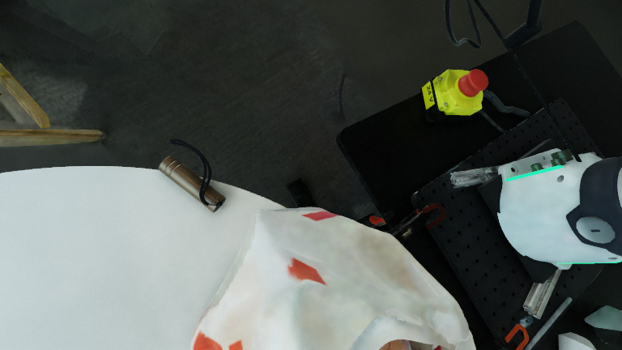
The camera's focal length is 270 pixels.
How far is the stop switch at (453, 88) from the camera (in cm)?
47.4
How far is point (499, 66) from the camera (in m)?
0.57
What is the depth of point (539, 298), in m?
0.42
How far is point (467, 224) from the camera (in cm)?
43.2
